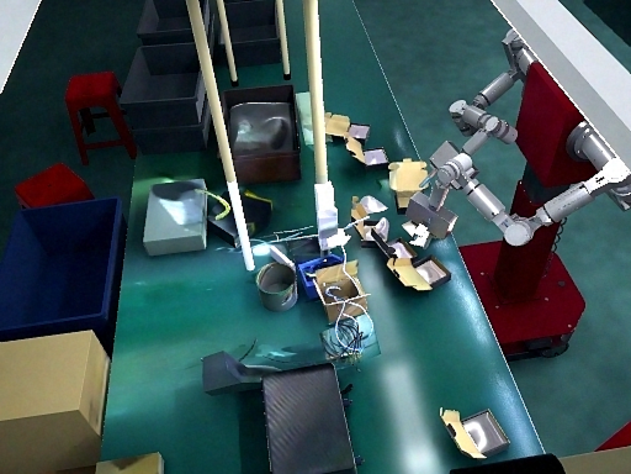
[INFO] direct distance the cardboard box near (388, 253)–the surface at (1, 403): 1.17 m
[INFO] the surface at (555, 269) minus the cardboard box near (388, 253) depth: 0.61 m
[INFO] the grey rectangular box near (165, 207) depth from viewpoint: 2.09 m
[INFO] direct distance the grey tub near (280, 279)–the surface at (555, 269): 1.25 m
[INFO] the grey tub near (280, 279) depth estimate: 1.90 m
[INFO] shallower of the surface at (620, 298) and the surface at (436, 459): The surface at (436, 459)
[INFO] measured depth of the surface at (28, 245): 2.25 m
